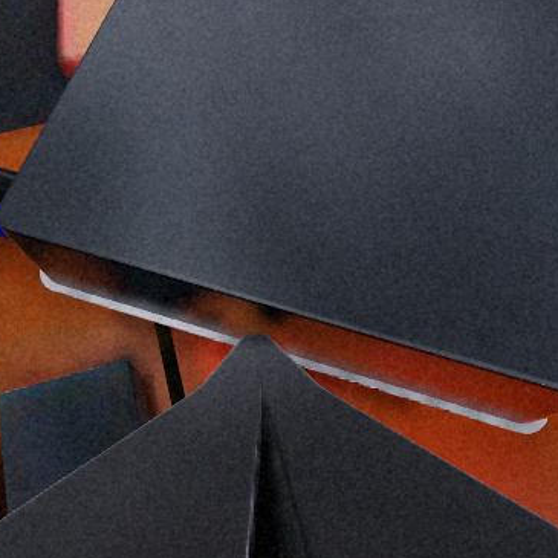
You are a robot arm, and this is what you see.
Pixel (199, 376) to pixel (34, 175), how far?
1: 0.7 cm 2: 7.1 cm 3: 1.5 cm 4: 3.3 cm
2
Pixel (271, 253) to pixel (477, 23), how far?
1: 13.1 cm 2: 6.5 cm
2
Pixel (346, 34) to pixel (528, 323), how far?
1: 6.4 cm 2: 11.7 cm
1
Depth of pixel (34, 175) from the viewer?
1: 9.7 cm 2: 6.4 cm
1
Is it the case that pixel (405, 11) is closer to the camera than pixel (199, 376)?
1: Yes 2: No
1
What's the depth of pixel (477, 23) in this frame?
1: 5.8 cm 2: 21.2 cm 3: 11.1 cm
3
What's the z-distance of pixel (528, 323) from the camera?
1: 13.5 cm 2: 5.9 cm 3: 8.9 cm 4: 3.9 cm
3
